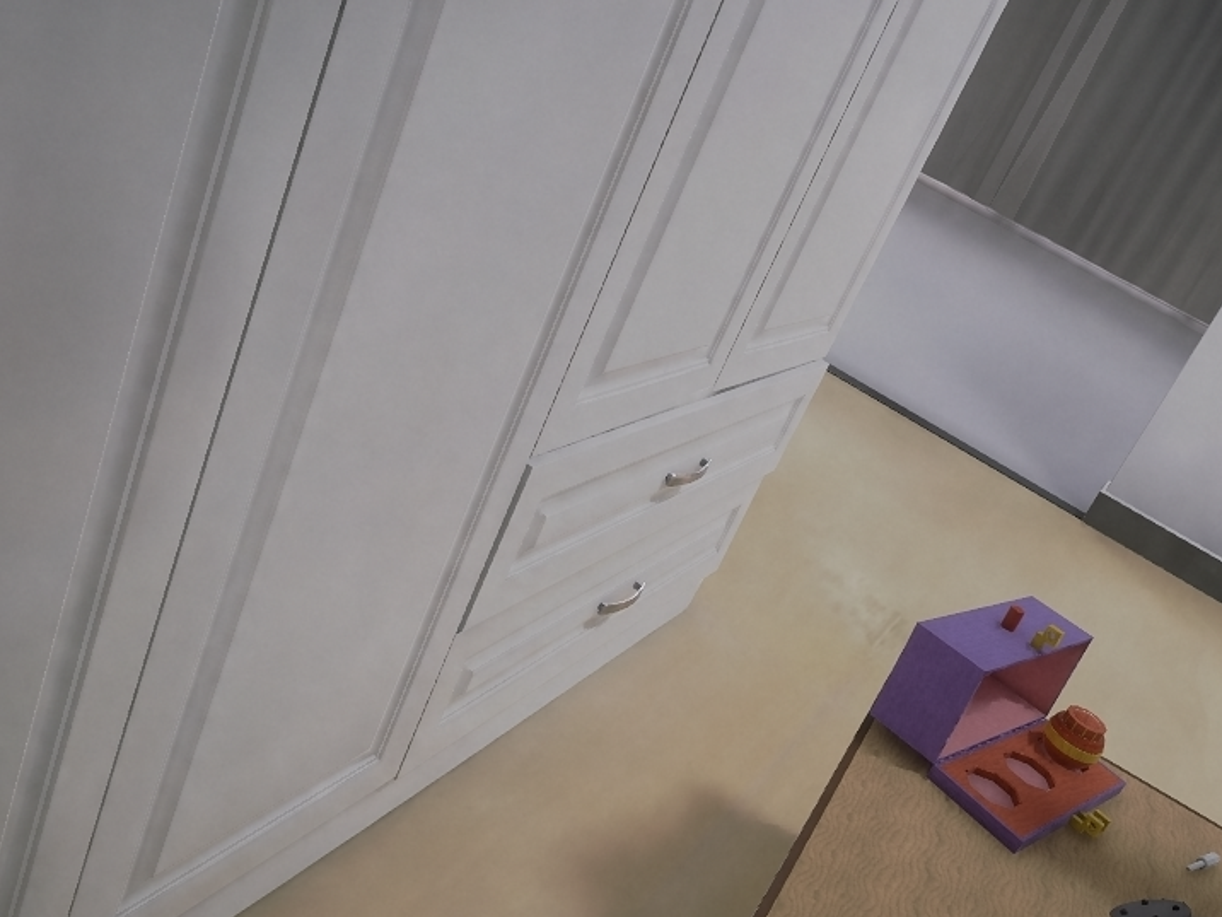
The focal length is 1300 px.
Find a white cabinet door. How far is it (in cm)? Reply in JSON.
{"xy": [709, 159], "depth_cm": 108.4}
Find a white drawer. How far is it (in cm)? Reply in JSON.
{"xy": [570, 501], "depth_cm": 123.9}
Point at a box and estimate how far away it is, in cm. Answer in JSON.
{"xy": [925, 700], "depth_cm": 124.8}
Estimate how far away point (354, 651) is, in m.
1.009
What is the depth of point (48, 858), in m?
0.797
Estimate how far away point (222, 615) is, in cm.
82.6
